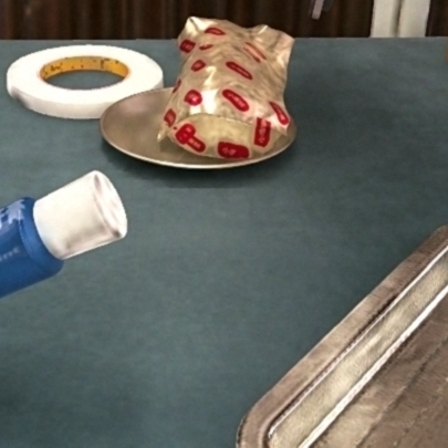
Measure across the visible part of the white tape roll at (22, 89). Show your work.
Actual size ≈ 12.0 cm
Edge pixels: (6, 81), (162, 81)
Apparent size = 162 - 6 = 156 px
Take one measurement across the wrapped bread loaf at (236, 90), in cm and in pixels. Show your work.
Actual size ≈ 7.5 cm
Edge pixels: (175, 82), (283, 97)
Apparent size = √((283 - 175)² + (97 - 82)²) = 109 px
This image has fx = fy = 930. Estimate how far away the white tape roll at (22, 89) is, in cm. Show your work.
Distance from the camera = focal length × actual size / apparent size = 930 × 12.0 / 156 = 71.5 cm
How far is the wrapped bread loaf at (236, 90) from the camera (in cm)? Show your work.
Distance from the camera = focal length × actual size / apparent size = 930 × 7.5 / 109 = 64.0 cm
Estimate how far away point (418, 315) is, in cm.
46.4
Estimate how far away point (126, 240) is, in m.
0.531
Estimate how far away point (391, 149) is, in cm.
64.3
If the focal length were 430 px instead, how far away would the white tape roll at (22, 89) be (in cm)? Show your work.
Distance from the camera = focal length × actual size / apparent size = 430 × 12.0 / 156 = 33.1 cm
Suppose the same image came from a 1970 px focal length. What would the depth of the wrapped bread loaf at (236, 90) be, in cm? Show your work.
Distance from the camera = focal length × actual size / apparent size = 1970 × 7.5 / 109 = 135.6 cm
